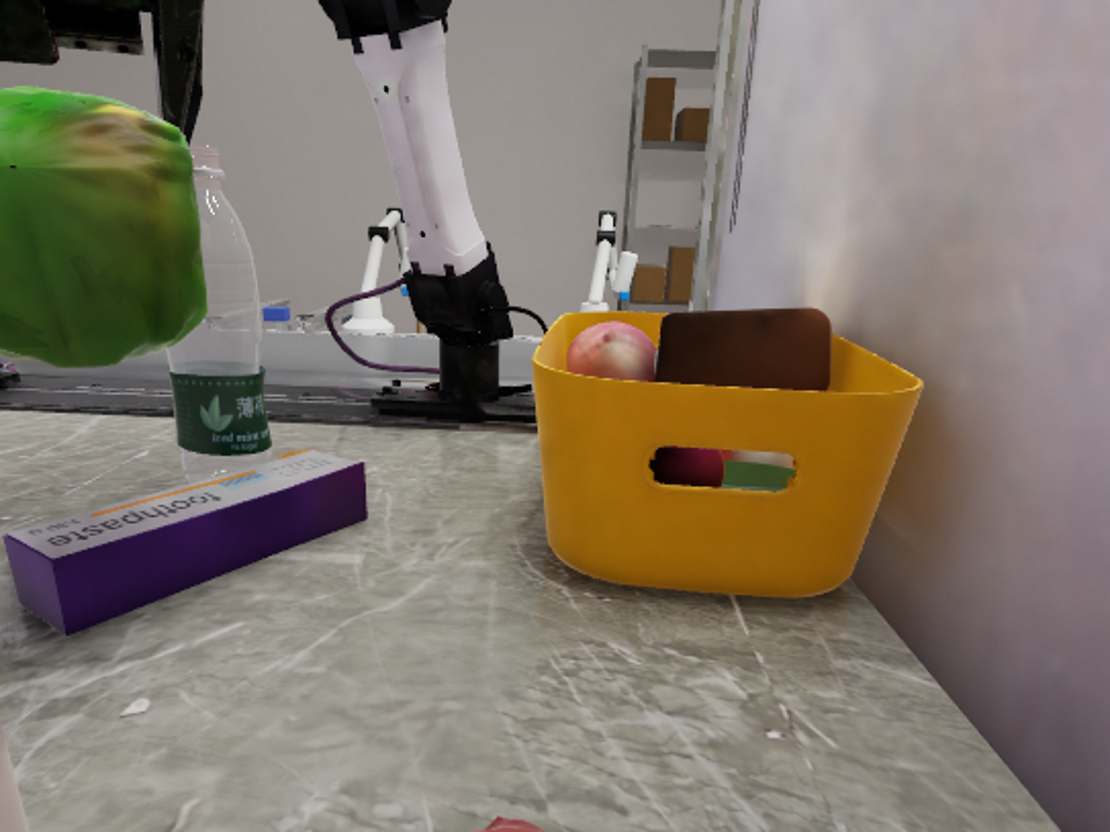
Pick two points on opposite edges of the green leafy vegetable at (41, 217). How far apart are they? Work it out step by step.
True size ≈ 9.5 cm
Edges: (41, 88), (41, 361)
Size in the image = 361 − 88 = 273 px
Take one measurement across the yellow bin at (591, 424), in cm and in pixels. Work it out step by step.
True size ≈ 18.0 cm
Edges: (537, 435), (886, 478)
Size in the image = √((886 − 537)² + (478 − 435)²) = 352 px
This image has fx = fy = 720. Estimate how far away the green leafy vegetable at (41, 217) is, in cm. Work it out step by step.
Distance = focal length × true size ÷ size in the image = 720 × 9.5 ÷ 273 = 25.1 cm
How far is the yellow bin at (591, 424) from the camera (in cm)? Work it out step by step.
Distance = focal length × true size ÷ size in the image = 720 × 18.0 ÷ 352 = 36.8 cm
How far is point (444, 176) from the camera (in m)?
0.629
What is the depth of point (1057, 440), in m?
0.298
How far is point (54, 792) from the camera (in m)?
0.250
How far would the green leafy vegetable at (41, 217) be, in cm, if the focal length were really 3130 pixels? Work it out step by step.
Distance = focal length × true size ÷ size in the image = 3130 × 9.5 ÷ 273 = 108.9 cm
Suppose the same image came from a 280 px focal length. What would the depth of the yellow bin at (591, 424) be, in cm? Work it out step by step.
Distance = focal length × true size ÷ size in the image = 280 × 18.0 ÷ 352 = 14.3 cm
